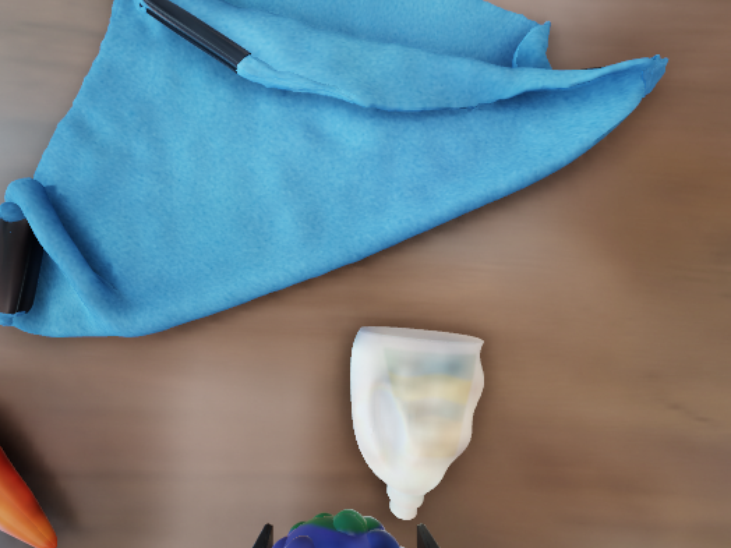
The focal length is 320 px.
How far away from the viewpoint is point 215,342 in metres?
0.163

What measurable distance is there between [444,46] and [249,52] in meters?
0.090

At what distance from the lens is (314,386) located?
0.559ft

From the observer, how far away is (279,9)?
14.8 centimetres

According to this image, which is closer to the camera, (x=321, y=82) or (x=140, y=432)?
(x=321, y=82)

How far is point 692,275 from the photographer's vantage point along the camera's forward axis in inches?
7.19

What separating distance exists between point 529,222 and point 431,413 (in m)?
0.107

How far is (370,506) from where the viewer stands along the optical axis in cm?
17.9

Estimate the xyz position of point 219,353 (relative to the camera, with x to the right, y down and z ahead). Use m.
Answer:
(-0.080, 0.043, 0.164)

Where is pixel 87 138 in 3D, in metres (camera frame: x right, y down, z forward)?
(-0.134, -0.065, 0.140)

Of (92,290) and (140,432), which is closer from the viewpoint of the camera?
(92,290)

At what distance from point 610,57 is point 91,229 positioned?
0.875 feet

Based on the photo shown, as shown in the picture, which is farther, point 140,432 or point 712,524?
point 712,524

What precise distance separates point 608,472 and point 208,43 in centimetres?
29.5

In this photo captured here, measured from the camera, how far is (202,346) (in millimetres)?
163

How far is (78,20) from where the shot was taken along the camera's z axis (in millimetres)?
144

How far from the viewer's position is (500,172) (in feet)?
0.514
